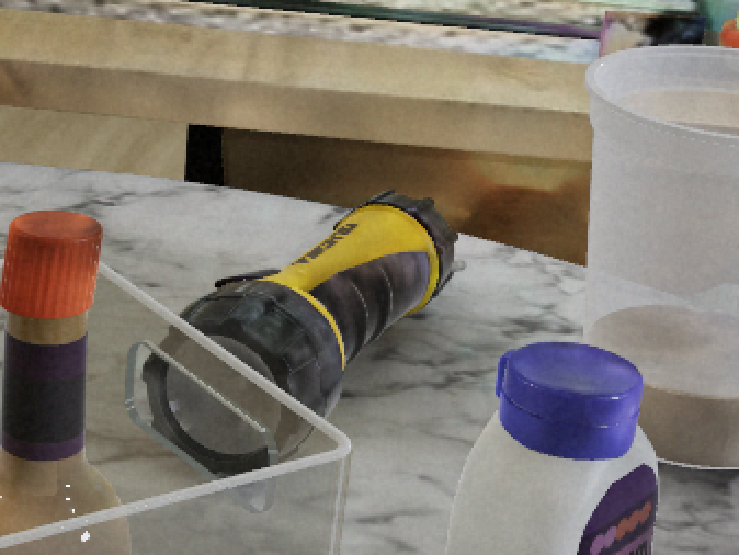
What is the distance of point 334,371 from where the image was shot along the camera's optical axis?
870 mm

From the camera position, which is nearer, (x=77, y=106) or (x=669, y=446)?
(x=669, y=446)

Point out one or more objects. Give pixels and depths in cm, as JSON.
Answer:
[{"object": "translucent plastic tub", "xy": [713, 198], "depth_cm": 86.1}]

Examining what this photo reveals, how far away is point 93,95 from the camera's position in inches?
44.38

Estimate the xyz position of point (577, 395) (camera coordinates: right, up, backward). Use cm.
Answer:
(5.7, -3.2, -64.4)

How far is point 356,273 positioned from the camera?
3.070 feet

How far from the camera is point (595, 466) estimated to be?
0.651 meters

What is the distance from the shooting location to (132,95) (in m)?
1.126

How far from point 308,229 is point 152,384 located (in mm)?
257

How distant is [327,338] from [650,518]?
8.42 inches

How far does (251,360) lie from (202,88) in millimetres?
283

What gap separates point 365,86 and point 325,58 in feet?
0.132

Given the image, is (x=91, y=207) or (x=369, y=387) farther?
(x=91, y=207)

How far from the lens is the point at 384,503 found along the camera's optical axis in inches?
33.95

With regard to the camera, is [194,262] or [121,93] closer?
[194,262]

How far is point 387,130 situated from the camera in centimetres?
112.6

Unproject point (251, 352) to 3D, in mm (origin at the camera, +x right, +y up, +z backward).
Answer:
(-43, -27, -863)

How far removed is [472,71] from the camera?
1.156 metres
